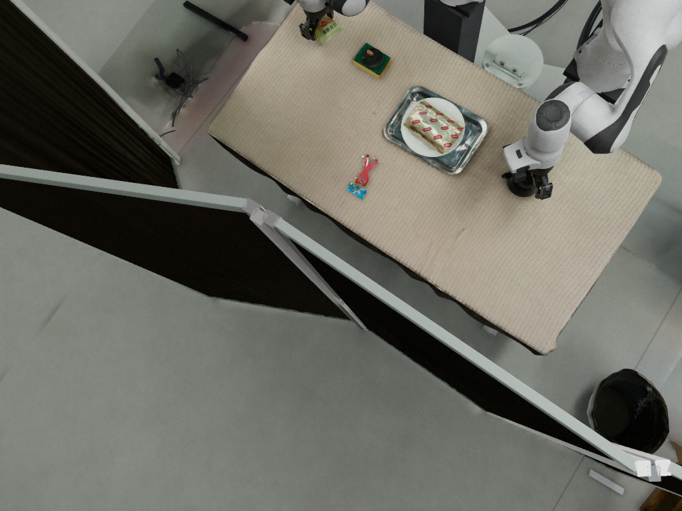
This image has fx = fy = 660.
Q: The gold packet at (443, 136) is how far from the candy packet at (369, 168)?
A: Roughly 0.23 meters.
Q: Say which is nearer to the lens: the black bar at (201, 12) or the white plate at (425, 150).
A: It looks like the white plate is nearer.
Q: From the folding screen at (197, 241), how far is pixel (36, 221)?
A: It comes to 0.38 meters.
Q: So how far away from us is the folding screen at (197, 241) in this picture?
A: Maybe 1.28 meters.
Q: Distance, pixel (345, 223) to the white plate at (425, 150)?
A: Straight line: 0.32 meters.
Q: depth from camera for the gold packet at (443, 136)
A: Close to 1.90 meters.
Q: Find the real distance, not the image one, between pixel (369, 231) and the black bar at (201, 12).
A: The distance is about 1.58 meters.
